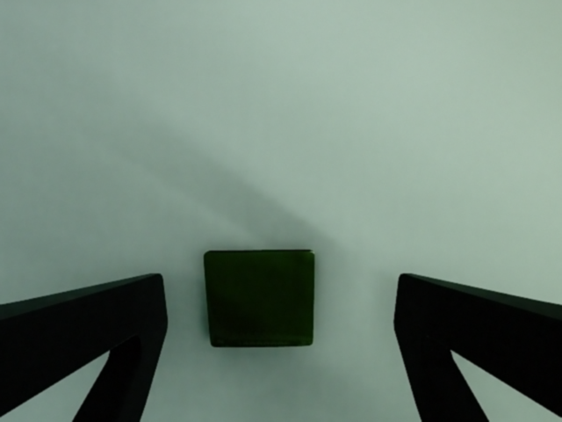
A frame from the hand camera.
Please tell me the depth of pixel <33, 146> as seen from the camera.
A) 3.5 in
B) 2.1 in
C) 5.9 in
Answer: A)
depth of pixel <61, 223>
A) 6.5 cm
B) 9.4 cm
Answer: B)
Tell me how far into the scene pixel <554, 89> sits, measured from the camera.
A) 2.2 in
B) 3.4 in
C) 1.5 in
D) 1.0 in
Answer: B)
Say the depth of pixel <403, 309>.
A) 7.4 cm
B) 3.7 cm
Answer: A)
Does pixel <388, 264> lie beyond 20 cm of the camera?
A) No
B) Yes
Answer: A)
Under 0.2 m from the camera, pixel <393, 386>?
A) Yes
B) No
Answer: A)
